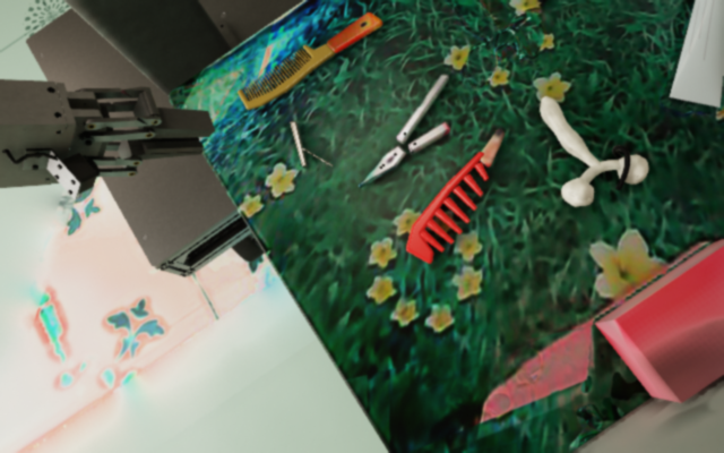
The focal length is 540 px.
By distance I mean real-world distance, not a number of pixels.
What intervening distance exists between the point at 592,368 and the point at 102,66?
1064mm

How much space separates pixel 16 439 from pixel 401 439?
1297 mm

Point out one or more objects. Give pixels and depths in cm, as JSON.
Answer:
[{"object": "multitool pliers", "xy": [417, 112], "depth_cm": 61.9}, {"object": "red comb", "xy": [415, 236], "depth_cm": 59.2}, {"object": "thin beige stick", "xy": [300, 153], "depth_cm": 63.5}]

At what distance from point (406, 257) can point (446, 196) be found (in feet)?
0.266

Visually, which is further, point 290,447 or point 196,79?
point 290,447

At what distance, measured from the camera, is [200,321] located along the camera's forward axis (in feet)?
4.553

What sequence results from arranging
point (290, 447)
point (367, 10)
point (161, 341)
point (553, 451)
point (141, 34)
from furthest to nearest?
point (161, 341) → point (290, 447) → point (141, 34) → point (367, 10) → point (553, 451)

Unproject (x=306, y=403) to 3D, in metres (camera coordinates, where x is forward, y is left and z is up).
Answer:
(1.302, 0.136, -0.429)

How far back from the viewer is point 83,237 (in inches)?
58.76

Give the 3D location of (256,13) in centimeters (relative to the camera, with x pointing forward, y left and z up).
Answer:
(108.1, 21.3, 42.9)

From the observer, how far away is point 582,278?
1.849ft

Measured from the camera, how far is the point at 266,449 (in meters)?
1.292

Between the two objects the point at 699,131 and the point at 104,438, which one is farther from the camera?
the point at 104,438

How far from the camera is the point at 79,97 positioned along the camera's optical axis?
0.420 m

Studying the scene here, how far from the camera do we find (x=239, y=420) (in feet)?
4.319

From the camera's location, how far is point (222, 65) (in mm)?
687

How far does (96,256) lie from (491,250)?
124.4 cm

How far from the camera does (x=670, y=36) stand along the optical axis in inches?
23.92
